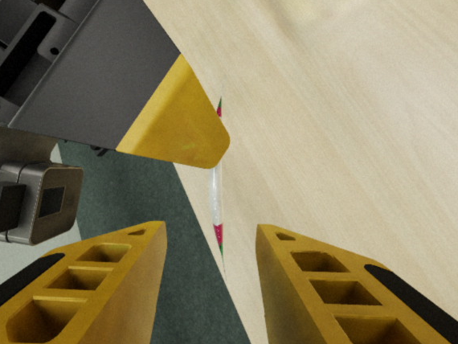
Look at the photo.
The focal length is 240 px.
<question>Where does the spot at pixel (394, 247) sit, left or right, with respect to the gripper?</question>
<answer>Easy: right.</answer>
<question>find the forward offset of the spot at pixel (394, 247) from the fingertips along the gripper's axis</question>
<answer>0.097 m ahead.</answer>
